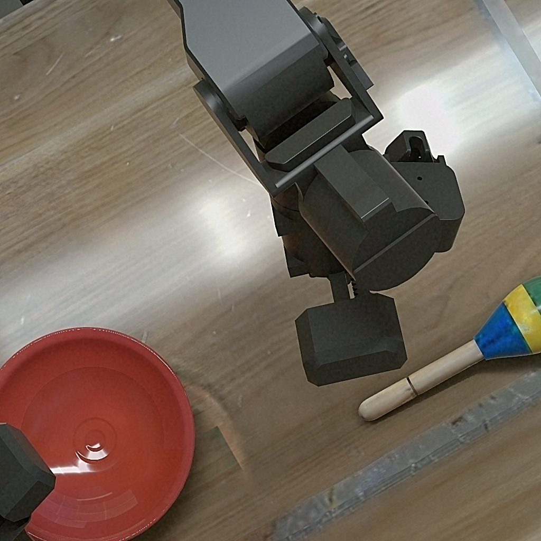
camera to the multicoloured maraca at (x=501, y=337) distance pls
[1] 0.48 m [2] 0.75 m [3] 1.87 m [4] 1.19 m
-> 4
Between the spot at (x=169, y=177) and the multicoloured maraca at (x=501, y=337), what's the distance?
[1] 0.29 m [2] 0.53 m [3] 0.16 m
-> 1
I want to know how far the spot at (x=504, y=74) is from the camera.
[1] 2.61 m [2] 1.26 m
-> 2
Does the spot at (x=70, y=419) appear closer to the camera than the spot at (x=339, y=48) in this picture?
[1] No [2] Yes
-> 1
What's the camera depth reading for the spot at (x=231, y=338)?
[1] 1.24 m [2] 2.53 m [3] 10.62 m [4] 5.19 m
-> 1
